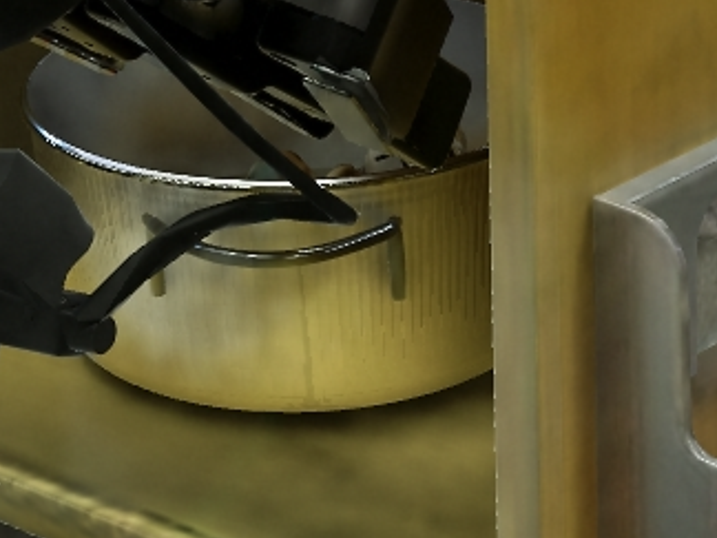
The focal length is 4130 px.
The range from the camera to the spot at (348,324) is 91.2 centimeters.
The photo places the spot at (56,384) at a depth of 95.3 centimeters.
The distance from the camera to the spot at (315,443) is 91.9 centimeters.
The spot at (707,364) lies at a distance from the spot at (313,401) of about 12.8 centimeters.
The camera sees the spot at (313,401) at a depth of 92.1 centimeters.
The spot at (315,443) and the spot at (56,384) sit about 7.0 centimeters from each other.
